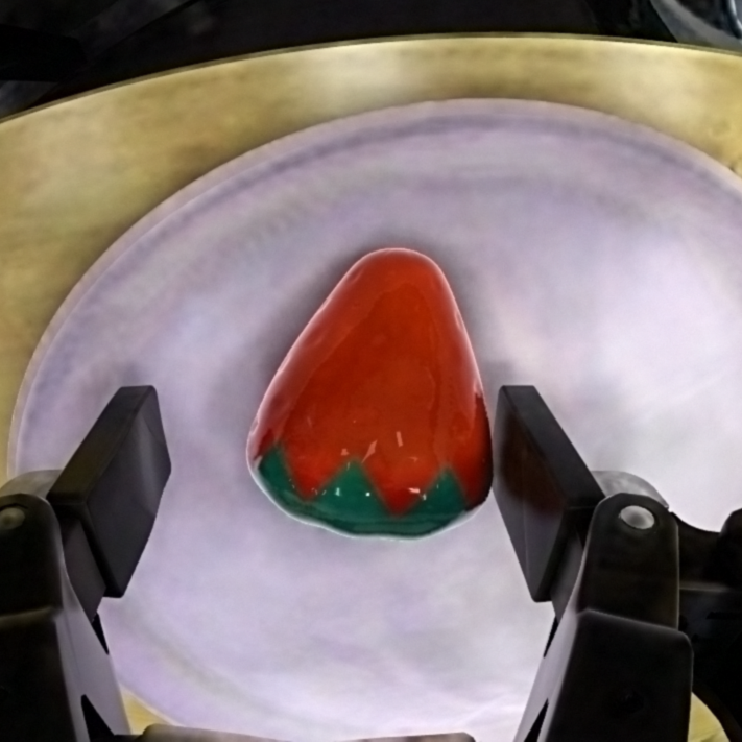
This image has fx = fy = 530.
Check the distance from my fingertips to point (741, 291). I need it in centimetres. Just the number. -> 10.5
How far must the jaws travel forward to reach the level of point (379, 561)? I need it in centimetres. Just the number. -> 1.1
whats the distance gripper tips -> point (267, 210)
I need it in centimetres. Just the number. -> 4.2
From the gripper's perspective, how far above or below its aim is point (379, 561)? I need it in centimetres. Just the number. Use signs: + is down. -> 5.7
Measure the sideways offset of point (379, 561) from the jaws. I need it in centimetres. Just the number. Use signs: + is left. -> -1.4
